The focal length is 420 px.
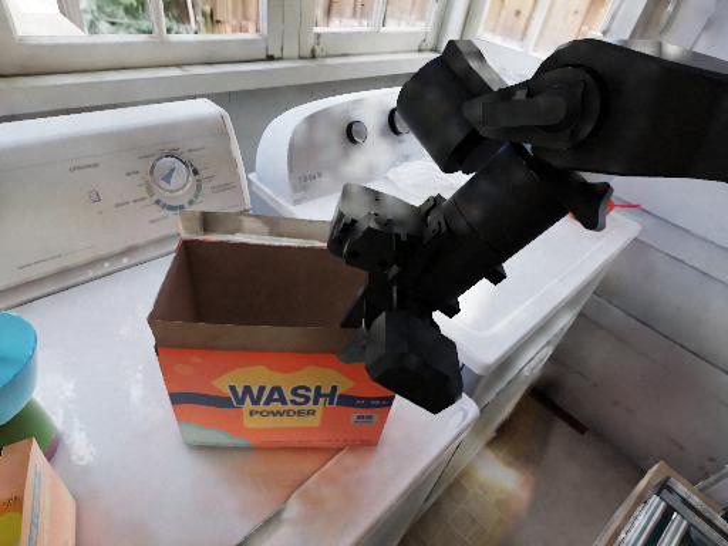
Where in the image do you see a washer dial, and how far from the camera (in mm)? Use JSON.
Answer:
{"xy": [165, 172], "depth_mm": 676}

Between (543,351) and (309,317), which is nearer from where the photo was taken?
(309,317)

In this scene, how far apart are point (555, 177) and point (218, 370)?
0.308m

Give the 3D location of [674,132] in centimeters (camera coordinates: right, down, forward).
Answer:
(12.6, -5.7, 16.9)

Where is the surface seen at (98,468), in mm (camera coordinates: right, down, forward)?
(-275, 203, 431)

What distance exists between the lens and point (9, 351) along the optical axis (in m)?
0.391

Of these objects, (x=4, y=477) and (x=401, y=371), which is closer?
(x=401, y=371)

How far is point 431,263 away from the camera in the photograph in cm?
27.1

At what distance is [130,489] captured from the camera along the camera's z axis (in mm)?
421

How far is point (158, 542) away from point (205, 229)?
0.323 m

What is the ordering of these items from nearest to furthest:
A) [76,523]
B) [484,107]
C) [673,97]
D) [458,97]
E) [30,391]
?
[673,97], [484,107], [458,97], [30,391], [76,523]

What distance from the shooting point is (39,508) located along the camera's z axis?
311 mm

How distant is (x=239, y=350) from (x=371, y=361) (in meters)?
0.163

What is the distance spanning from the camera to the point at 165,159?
2.211ft

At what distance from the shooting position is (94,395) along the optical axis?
48.9 centimetres

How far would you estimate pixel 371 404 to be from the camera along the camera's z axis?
433 mm

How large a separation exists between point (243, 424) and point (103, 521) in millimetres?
151

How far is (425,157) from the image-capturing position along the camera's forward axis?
3.427ft
